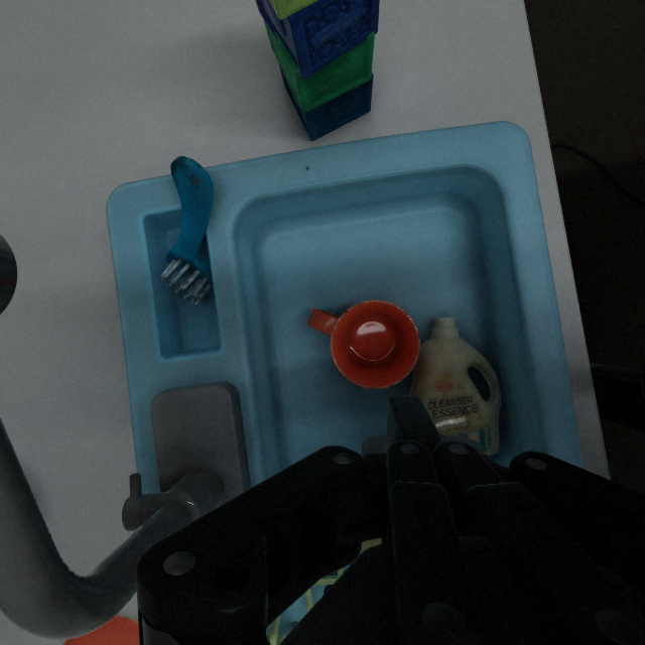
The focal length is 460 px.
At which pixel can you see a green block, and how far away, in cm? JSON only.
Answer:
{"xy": [355, 73], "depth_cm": 30.8}

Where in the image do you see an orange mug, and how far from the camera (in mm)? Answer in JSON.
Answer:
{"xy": [387, 340], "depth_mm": 335}

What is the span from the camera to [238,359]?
283 millimetres

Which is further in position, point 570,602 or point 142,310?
point 142,310

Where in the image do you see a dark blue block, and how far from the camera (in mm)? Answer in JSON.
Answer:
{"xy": [359, 100], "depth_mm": 353}

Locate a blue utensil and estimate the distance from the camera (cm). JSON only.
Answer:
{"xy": [192, 263], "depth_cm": 28.5}

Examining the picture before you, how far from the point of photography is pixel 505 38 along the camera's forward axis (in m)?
0.373

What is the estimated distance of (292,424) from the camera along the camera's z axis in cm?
33.6

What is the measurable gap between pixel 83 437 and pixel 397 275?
0.293m

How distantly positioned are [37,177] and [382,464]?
1.349 ft

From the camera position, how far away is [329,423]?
335 millimetres

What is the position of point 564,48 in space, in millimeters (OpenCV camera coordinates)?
(534, -602, 1013)

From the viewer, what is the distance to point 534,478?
4.35 inches

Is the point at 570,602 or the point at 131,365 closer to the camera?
the point at 570,602

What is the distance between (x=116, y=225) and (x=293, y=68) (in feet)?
0.478

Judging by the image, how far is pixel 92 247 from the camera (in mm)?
392

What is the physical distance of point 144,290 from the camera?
0.945ft

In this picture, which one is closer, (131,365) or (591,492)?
(591,492)

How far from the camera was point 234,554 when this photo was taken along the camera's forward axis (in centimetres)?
8.2

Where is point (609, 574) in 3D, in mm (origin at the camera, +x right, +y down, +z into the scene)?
(52, 46, 83)

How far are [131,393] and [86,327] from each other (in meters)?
0.137
